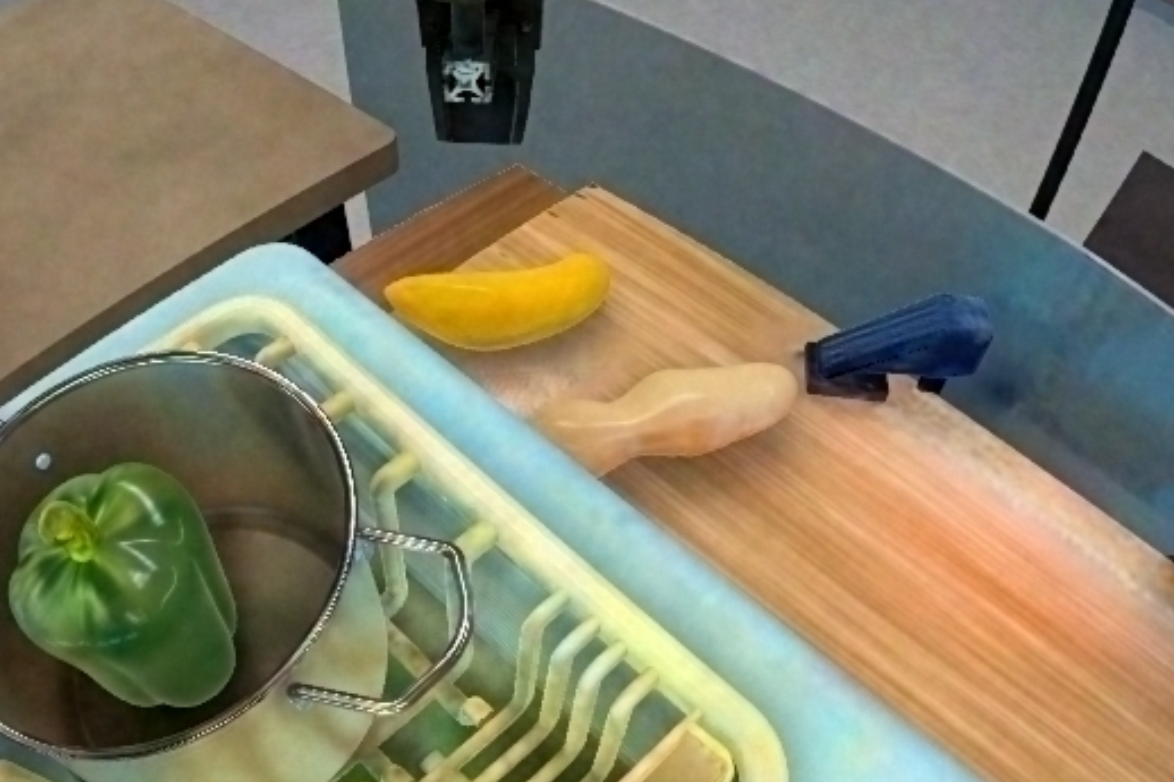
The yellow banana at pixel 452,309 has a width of 2.8 centimetres.
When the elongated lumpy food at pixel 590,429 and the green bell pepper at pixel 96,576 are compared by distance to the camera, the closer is the green bell pepper.
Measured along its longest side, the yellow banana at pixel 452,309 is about 7.6 centimetres.
